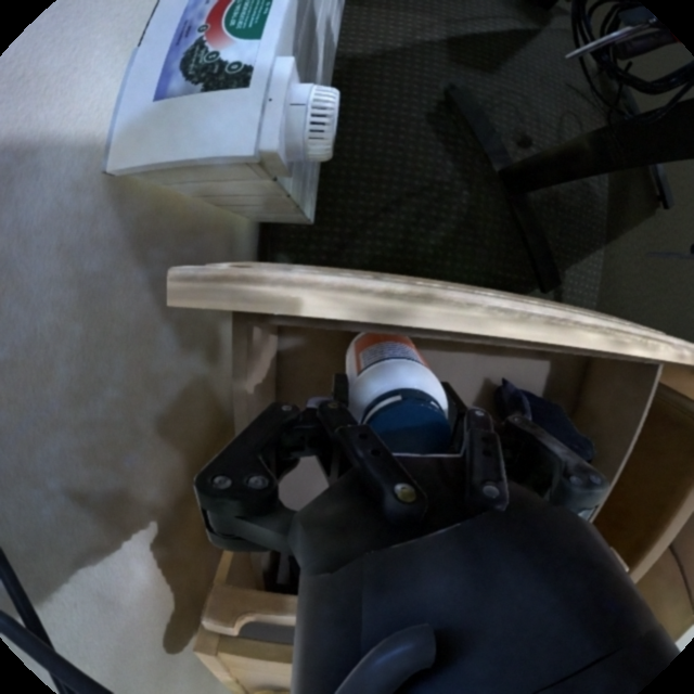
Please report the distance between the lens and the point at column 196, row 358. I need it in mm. 397 mm.
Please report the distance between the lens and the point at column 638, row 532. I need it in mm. 211 mm.
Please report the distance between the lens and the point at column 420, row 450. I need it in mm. 125 mm.
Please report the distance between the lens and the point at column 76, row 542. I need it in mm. 140 mm.
